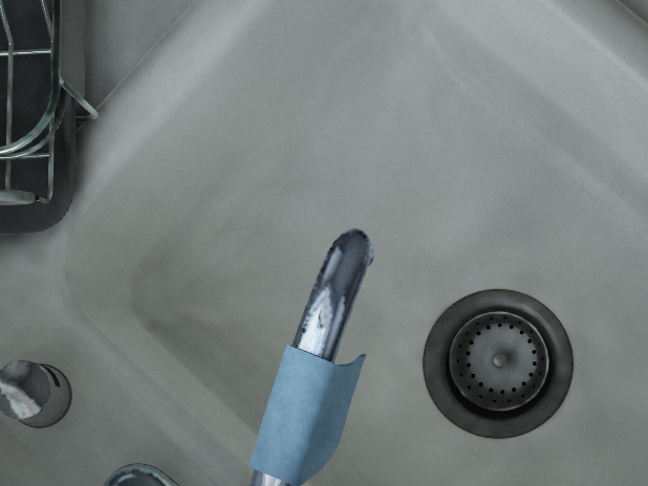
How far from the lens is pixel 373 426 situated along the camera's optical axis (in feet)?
4.929

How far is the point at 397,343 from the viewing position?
4.964 ft

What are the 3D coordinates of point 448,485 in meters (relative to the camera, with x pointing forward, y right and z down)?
(1.487, 0.096, 0.188)

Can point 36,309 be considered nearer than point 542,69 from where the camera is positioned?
Yes

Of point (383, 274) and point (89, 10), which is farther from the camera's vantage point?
point (383, 274)

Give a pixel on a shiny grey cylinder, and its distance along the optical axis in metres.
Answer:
(33, 384), 1.285 metres

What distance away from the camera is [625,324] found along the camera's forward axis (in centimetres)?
149.1

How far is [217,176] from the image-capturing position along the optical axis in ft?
4.920

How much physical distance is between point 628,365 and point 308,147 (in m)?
0.305

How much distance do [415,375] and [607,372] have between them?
0.489 ft

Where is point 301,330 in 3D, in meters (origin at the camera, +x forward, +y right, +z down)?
(1.179, -0.014, 0.054)

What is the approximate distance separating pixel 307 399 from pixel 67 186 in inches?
10.37

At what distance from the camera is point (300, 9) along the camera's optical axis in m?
1.412

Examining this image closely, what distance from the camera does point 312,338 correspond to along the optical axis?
1175 mm

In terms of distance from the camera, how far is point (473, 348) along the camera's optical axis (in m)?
1.536

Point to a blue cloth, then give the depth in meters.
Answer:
(298, 401), 1.182 meters

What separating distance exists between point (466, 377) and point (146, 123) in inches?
13.98

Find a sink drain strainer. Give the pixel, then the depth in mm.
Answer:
[491, 346], 1534 mm

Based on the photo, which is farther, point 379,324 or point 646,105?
point 379,324

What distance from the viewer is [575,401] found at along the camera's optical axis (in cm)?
148.8
